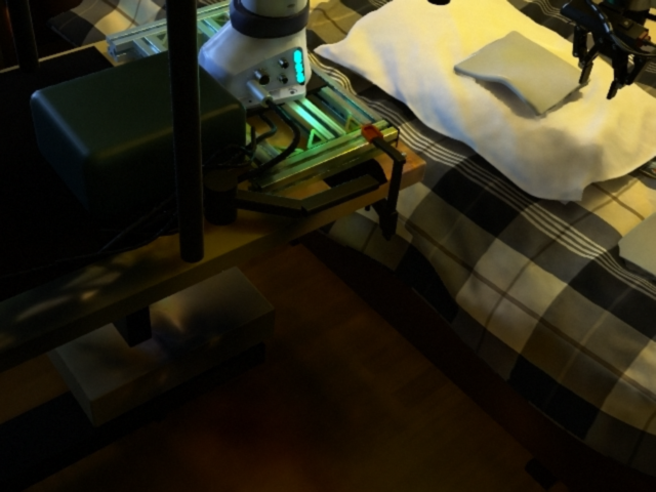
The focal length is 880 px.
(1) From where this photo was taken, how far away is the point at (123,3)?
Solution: Seen from the camera, the point at (123,3) lies at a depth of 2.11 m.
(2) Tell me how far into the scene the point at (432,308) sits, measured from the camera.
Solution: Along the camera's viewing axis, the point at (432,308) is 1.59 m out.
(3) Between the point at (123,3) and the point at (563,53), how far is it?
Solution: The actual distance between the point at (563,53) and the point at (123,3) is close to 1.04 m.
